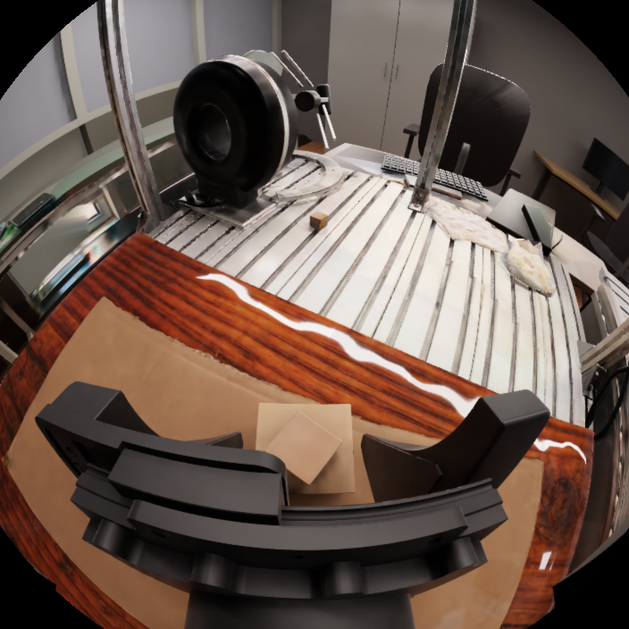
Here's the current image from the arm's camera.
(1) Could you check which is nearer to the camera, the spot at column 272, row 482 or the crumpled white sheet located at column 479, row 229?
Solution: The spot at column 272, row 482 is nearer the lens.
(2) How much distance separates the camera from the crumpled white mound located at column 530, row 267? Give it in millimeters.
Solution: Looks like 338 millimeters.
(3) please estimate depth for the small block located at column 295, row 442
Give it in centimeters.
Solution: 12.1 centimeters from the camera.
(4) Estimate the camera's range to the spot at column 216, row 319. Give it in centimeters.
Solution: Estimated at 28.0 centimeters.
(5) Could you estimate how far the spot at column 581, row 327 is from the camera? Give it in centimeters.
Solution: The depth is 28.9 centimeters.
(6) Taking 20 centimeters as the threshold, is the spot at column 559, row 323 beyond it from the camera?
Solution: yes
